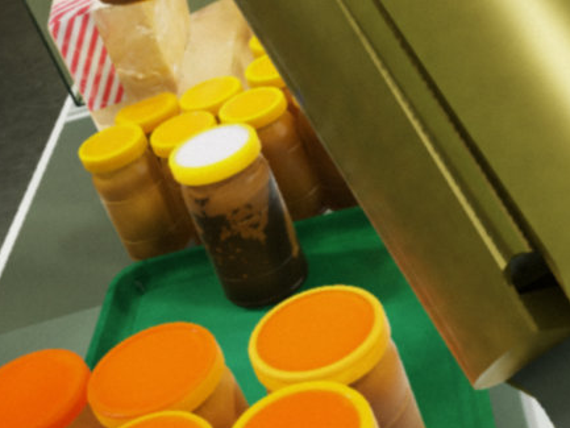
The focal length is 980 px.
In camera coordinates, the spot at column 267, row 182 has a depth of 743 mm.
The straight-line distance between the spot at column 511, row 21 and the spot at column 77, row 411 is 423 mm.
The estimated depth of the spot at column 511, row 21 from the camera is 166 mm.
